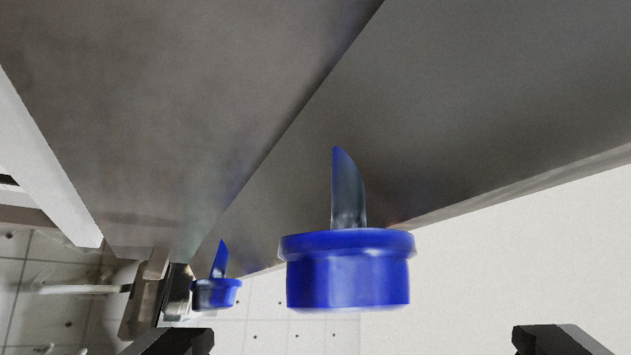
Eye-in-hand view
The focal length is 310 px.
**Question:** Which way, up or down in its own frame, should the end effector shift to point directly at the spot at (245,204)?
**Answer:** Up

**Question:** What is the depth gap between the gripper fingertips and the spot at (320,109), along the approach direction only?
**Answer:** 4.1 cm

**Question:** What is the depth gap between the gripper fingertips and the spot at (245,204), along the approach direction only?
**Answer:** 14.3 cm

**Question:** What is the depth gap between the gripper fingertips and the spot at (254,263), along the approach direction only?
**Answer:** 17.8 cm

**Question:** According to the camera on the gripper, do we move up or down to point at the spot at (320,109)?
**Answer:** Up

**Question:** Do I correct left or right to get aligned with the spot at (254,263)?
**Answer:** Left

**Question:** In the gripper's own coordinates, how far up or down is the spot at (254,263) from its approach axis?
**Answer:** 3.8 cm down

